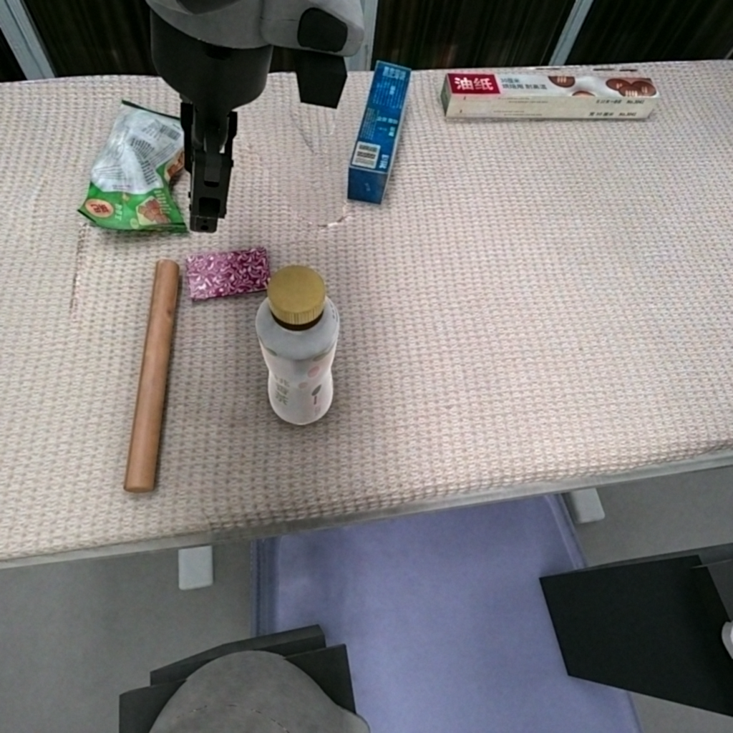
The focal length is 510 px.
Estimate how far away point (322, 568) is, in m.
0.812
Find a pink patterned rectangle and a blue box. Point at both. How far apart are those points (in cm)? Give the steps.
Pink patterned rectangle: at (241, 263), depth: about 57.1 cm
Blue box: at (379, 154), depth: about 60.1 cm
Offset in the image plane: about 20.3 cm
Depth offset = 60.1 - 57.1 = 3.0 cm
Straight-line distance = sqrt(offset in the image plane^2 + depth offset^2) = sqrt(20.3^2 + 3.0^2) = 20.5 cm
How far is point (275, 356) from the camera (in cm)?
37.0
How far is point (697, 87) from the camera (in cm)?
80.3
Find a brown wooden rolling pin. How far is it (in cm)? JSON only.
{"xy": [147, 428], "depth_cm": 46.4}
